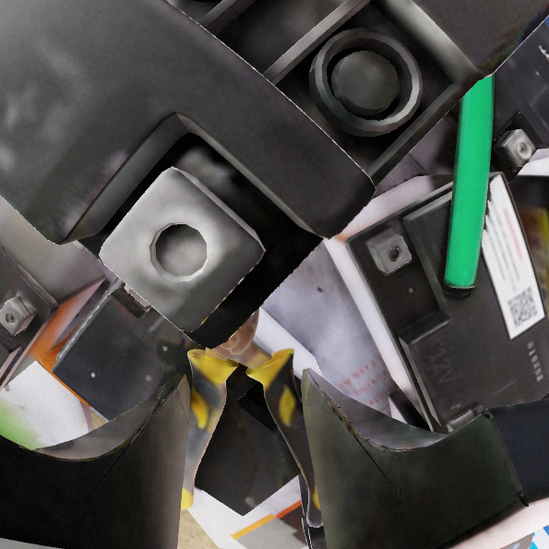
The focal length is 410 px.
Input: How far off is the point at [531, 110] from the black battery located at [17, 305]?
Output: 225 mm.
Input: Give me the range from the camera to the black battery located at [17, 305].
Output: 145 mm.
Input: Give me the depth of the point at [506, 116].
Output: 137 mm.
